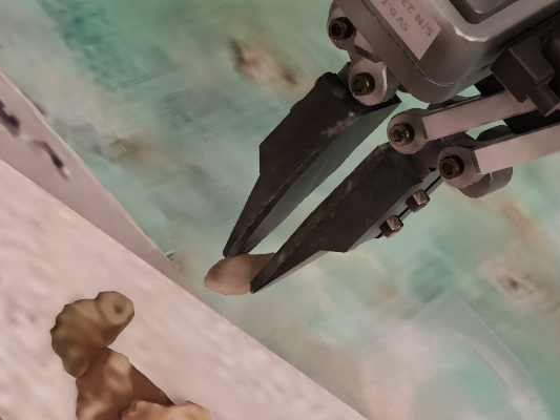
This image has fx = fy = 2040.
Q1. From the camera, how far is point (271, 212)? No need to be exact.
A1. 19 inches.

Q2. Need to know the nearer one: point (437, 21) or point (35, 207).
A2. Should be point (437, 21).

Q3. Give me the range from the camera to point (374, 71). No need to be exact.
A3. Looks like 18 inches.

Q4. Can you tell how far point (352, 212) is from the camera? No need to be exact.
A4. Point (352, 212) sits about 18 inches away.

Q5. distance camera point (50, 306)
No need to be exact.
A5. That's 19 inches.

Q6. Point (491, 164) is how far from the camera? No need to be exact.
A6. Somewhere near 17 inches.

